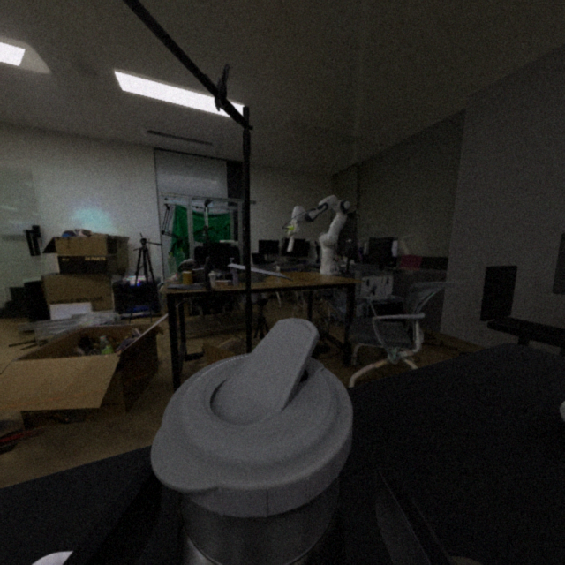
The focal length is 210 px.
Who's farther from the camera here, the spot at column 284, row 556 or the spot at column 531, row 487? spot at column 531, row 487
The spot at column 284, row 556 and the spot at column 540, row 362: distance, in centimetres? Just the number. 88.9
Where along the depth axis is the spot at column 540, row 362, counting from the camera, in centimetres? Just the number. 59.0
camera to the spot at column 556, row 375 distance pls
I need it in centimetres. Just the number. 52.7
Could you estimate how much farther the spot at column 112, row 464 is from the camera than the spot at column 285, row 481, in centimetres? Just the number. 23.9
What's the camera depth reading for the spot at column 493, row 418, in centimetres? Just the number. 39.1
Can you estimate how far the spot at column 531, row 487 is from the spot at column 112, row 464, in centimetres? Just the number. 56.6
